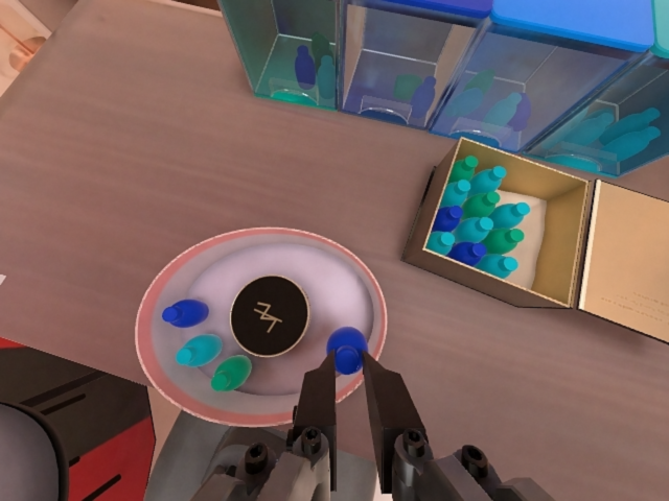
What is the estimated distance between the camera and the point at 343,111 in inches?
11.27

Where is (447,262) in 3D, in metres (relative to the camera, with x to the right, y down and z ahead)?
(0.102, 0.011, 0.192)

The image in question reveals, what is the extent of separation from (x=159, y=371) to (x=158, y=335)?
0.032m

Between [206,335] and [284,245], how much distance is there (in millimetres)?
115

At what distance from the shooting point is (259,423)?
0.525ft

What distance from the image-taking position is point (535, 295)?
18.3 centimetres

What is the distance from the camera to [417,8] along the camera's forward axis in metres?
0.174

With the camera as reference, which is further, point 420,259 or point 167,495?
point 167,495

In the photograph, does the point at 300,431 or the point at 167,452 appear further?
the point at 167,452

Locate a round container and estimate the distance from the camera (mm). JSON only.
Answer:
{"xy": [258, 306], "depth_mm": 200}

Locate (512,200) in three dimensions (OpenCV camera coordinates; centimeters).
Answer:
(20.6, -5.7, 24.8)

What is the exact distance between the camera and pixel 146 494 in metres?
0.521

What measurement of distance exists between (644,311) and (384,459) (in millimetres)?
259

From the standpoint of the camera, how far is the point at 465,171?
0.723 ft

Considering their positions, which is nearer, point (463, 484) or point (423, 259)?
point (463, 484)

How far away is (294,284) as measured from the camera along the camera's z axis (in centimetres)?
20.6

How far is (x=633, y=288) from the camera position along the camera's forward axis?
17.7 centimetres

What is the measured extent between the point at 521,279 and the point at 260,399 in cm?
28.5
